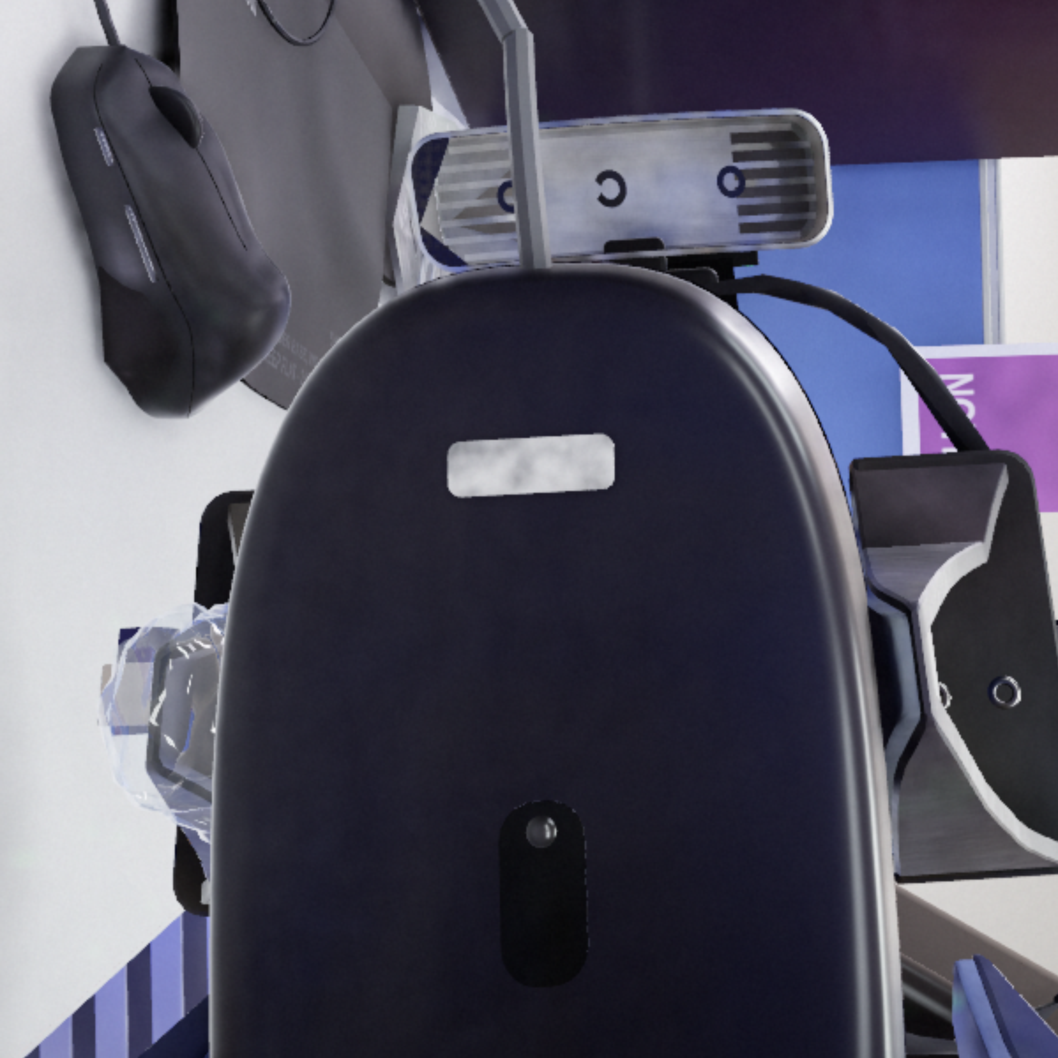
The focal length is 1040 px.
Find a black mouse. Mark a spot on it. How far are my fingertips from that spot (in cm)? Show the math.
Where the fingertips would meet: pixel (610, 1027), depth ≈ 9.7 cm
Black mouse: pixel (135, 195), depth ≈ 30.1 cm
Ahead = object depth - fingertip depth = 30.1 - 9.7 = 20.4 cm
Right of the fingertips ≈ -15.1 cm
Down from the fingertips ≈ -12.0 cm
Total distance = √(ahead² + right² + down²) = √(20.4² + (-15.1)² + (-12.0)²) = 28.1 cm
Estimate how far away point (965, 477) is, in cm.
15.4
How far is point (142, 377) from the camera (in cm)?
32.6
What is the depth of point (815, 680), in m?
0.075
